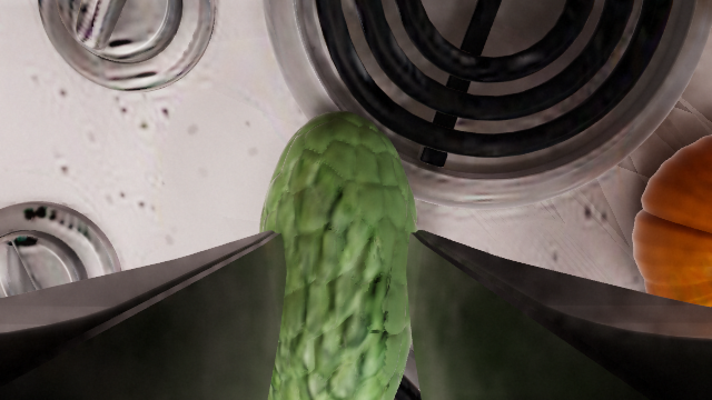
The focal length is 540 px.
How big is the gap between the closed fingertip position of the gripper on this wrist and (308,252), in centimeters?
2.2

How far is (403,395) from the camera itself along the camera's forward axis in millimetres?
162

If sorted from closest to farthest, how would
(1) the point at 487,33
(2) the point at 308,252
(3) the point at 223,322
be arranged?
(3) the point at 223,322
(2) the point at 308,252
(1) the point at 487,33

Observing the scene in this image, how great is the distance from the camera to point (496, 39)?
0.162 metres

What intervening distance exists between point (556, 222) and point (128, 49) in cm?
14.1

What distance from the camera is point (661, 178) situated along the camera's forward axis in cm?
14.9

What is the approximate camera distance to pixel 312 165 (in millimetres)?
128

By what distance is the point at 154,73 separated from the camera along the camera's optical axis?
6.41 inches

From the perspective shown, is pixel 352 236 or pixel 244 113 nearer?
pixel 352 236

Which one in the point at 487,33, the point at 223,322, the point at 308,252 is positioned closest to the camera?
the point at 223,322

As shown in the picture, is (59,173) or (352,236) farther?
(59,173)

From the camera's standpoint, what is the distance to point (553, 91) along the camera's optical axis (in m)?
0.150

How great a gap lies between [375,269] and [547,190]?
0.227 feet

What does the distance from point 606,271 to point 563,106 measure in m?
0.056

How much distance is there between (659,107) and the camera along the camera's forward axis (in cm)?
15.7

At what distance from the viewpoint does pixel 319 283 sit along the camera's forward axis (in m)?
0.120

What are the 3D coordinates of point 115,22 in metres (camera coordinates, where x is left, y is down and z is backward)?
(0.069, -0.051, -0.154)

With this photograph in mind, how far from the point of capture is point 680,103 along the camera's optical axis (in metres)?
0.168

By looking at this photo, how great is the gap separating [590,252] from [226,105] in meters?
0.126

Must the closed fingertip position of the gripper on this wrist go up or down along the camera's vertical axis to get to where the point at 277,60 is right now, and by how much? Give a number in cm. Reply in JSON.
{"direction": "up", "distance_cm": 5.1}

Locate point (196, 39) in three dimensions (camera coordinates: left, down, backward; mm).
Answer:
(48, -48, -162)

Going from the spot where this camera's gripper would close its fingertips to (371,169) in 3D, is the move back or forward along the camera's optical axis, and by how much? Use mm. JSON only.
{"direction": "forward", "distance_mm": 28}

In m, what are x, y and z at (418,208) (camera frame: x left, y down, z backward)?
(-0.020, 0.003, -0.174)

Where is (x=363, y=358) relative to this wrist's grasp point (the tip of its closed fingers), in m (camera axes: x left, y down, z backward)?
(-0.004, 0.026, -0.018)

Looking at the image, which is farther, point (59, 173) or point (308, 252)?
point (59, 173)

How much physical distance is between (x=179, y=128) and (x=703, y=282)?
0.153m
